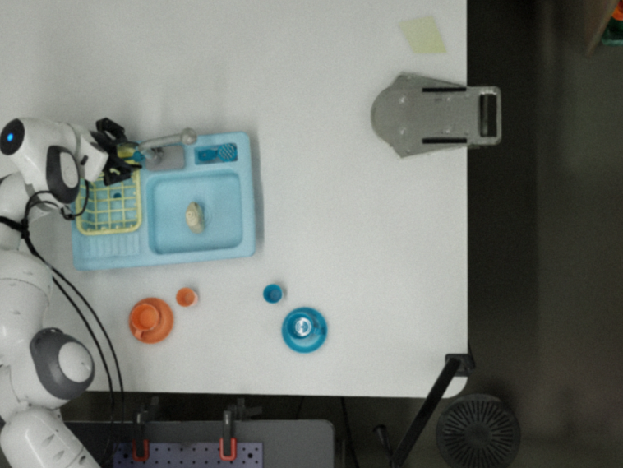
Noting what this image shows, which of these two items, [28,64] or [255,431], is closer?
[255,431]

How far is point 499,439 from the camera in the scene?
293.1 centimetres

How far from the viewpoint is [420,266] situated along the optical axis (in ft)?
7.734

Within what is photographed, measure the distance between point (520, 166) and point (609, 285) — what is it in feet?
1.305

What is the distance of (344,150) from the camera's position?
240.6cm

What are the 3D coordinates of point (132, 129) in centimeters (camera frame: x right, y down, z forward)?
(-39.7, -23.2, 246.8)

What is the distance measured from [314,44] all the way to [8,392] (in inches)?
40.87

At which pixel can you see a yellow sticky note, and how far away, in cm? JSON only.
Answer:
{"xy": [420, 32], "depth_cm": 241.4}

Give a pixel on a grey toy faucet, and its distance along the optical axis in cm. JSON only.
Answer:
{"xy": [168, 161], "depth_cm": 233.1}

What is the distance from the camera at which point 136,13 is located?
249.9 centimetres

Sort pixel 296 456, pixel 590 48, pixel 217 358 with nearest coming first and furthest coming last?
pixel 296 456
pixel 217 358
pixel 590 48

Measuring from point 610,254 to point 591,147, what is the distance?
0.968ft

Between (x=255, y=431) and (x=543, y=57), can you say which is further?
(x=543, y=57)

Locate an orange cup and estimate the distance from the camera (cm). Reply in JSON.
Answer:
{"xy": [146, 319], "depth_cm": 240.6}

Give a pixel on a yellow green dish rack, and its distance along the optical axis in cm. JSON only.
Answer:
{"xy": [137, 205], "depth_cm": 233.6}

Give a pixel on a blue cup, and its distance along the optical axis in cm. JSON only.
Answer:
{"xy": [297, 331], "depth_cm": 236.4}

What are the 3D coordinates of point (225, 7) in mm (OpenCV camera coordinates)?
(-193, -507, 2476)

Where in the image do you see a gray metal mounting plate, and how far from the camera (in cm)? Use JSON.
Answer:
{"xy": [442, 111], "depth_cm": 236.9}

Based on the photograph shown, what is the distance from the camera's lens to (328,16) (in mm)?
2446

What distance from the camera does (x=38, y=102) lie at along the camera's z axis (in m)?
2.502

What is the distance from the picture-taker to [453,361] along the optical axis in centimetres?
184.0

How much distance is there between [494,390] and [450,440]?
17.6 centimetres

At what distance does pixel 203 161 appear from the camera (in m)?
2.374
